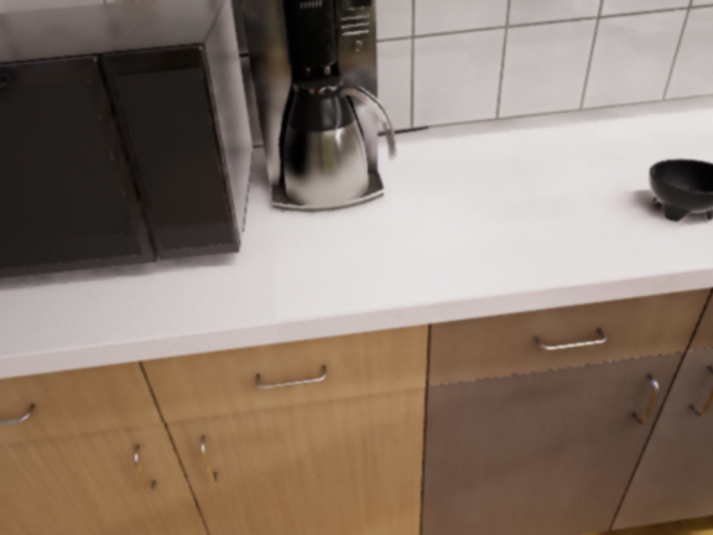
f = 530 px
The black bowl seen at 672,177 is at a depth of 91.4 centimeters.
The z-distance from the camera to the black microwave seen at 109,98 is 65.7 centimeters.
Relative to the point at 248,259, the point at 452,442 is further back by 12.7 centimeters.
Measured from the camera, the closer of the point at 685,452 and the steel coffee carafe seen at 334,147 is the steel coffee carafe seen at 334,147.
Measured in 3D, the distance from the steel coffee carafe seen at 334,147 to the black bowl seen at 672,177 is 56.6 centimeters.
